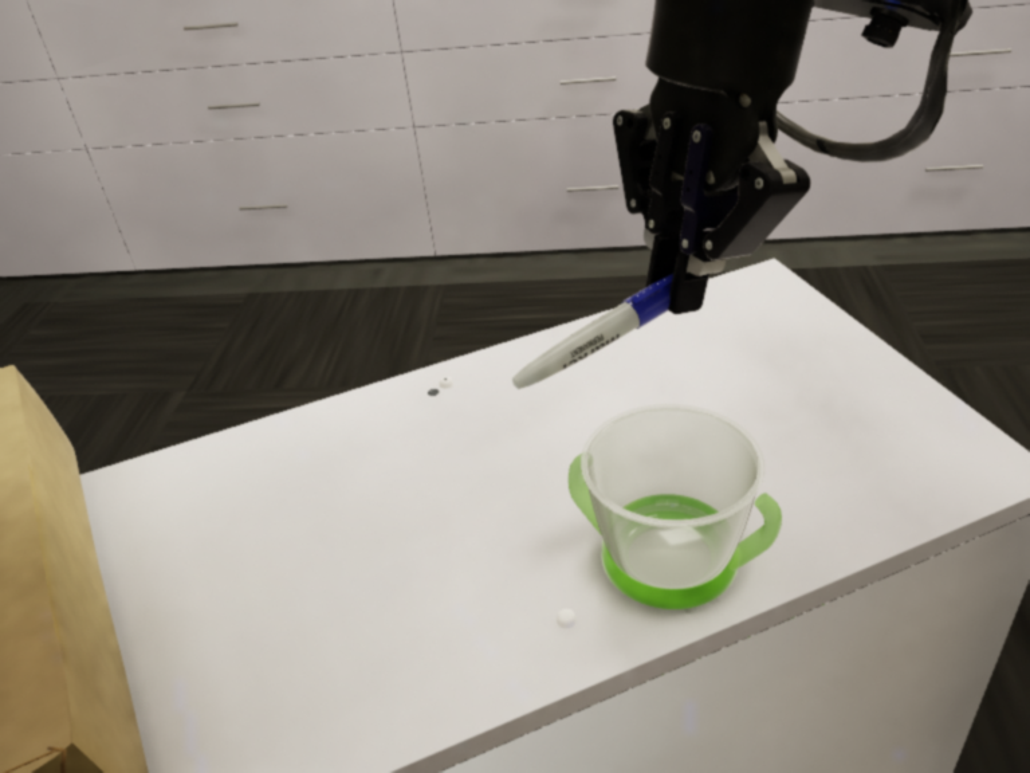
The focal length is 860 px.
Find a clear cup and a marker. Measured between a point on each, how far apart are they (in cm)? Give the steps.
Clear cup: at (640, 459), depth ≈ 47.4 cm
Marker: at (538, 368), depth ≈ 46.5 cm
Gap across the image ≈ 7.6 cm
Depth gap = 47.4 - 46.5 = 0.9 cm
Straight-line distance = √(gap across the image² + depth gap²) = √(7.6² + 0.9²) = 7.7 cm
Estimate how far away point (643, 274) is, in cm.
200.7
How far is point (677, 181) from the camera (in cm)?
46.9
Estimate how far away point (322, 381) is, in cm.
177.8
